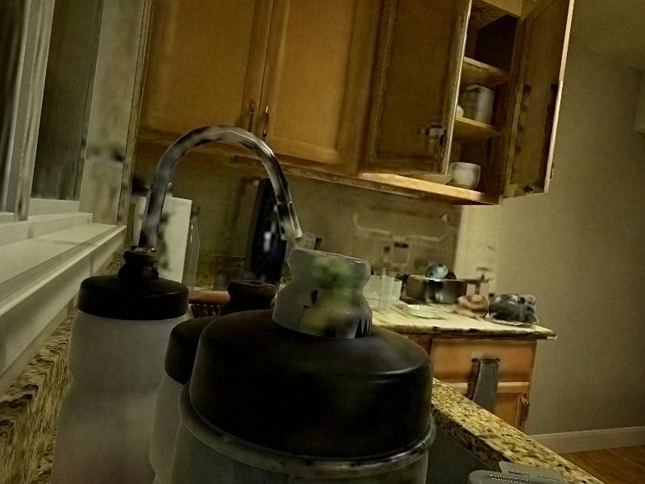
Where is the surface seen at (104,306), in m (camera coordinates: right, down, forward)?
(-0.130, 0.039, 0.266)

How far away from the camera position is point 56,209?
913 mm

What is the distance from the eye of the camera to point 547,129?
1.548 meters

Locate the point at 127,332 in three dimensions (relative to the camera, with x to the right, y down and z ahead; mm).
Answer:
(-118, 55, 267)

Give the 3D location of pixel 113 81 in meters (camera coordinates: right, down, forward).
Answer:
(-0.560, -0.429, 1.179)

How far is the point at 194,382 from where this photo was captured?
10.8 centimetres

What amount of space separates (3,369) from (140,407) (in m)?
0.092

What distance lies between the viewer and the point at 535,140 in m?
1.635

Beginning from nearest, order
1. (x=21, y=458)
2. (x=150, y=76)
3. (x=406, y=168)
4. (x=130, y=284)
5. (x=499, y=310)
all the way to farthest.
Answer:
(x=130, y=284), (x=21, y=458), (x=150, y=76), (x=406, y=168), (x=499, y=310)

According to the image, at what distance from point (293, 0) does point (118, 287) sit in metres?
1.491

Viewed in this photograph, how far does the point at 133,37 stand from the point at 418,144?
916 mm

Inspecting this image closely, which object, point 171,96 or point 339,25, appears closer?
point 171,96

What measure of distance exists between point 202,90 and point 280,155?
1.065 feet

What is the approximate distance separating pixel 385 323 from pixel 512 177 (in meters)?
0.935

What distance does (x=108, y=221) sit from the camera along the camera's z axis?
120.2 centimetres

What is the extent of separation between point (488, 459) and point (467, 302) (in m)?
1.142

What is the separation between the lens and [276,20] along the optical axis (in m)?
1.466

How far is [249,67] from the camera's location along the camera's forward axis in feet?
4.759

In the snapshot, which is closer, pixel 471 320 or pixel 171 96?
pixel 171 96

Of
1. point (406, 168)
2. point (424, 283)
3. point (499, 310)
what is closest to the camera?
point (406, 168)

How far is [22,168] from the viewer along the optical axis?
574mm

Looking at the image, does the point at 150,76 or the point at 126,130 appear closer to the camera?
the point at 126,130

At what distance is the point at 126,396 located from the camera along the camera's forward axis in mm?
273
